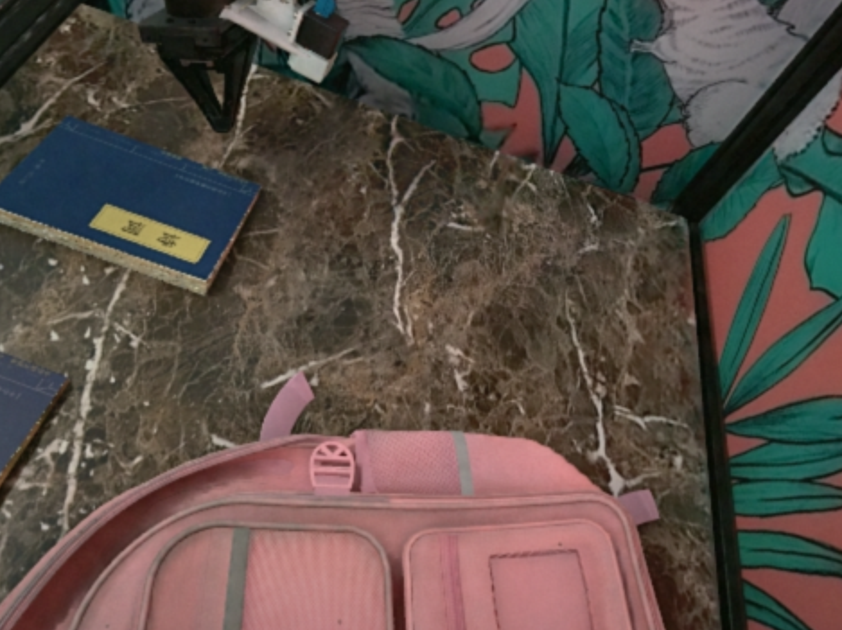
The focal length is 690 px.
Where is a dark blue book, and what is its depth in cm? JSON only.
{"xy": [70, 191], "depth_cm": 57.7}
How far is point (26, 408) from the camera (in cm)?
47.1
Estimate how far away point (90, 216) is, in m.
0.565
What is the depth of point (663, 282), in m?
0.716
